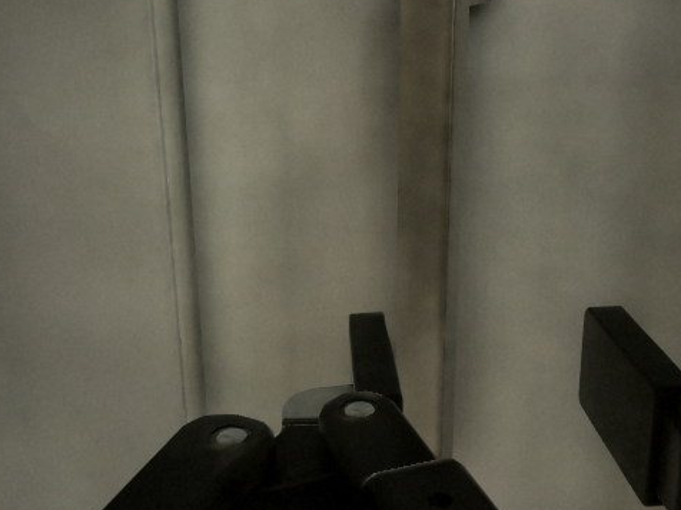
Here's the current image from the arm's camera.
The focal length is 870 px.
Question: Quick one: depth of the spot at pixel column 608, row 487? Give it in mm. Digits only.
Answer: 226

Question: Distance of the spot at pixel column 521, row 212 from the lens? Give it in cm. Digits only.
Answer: 21.2

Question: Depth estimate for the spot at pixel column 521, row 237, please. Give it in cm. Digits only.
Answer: 21.4

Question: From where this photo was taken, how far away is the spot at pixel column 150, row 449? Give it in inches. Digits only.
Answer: 10.5

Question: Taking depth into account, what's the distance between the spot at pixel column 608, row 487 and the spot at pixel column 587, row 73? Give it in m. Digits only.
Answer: 0.107

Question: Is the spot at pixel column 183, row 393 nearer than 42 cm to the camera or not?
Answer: yes

